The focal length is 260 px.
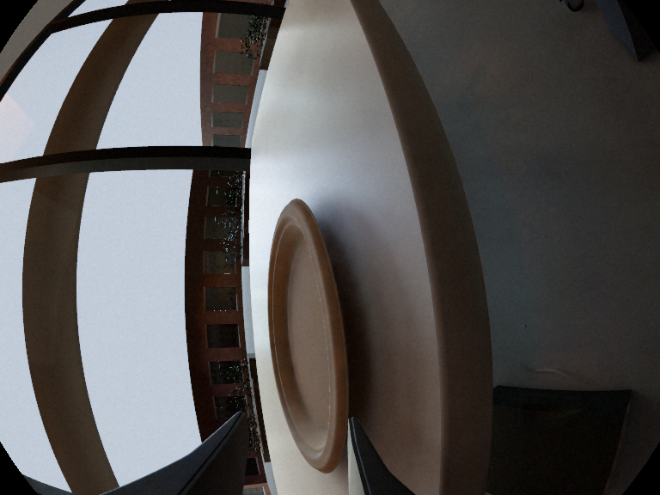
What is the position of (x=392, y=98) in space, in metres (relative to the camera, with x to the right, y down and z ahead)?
(0.029, -0.068, 0.105)

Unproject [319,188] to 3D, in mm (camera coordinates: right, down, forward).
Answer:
(-8, -44, 195)

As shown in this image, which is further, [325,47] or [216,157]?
[216,157]

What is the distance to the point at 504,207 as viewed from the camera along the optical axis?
73.9 centimetres

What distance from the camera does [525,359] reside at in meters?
0.628

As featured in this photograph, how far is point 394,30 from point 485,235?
2.817 feet

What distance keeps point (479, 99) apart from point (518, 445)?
46.05 inches

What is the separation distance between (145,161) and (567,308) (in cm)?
153.8

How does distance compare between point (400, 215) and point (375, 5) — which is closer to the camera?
point (400, 215)

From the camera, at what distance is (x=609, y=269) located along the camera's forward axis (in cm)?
40.0

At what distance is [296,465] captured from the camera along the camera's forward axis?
0.294 metres

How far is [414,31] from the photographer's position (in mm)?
1051

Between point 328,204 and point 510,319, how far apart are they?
0.840 m

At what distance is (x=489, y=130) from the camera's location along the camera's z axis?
0.765 m

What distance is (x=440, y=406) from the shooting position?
7.5 centimetres

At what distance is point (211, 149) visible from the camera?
0.931 metres

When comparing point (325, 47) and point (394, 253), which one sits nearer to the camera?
point (394, 253)
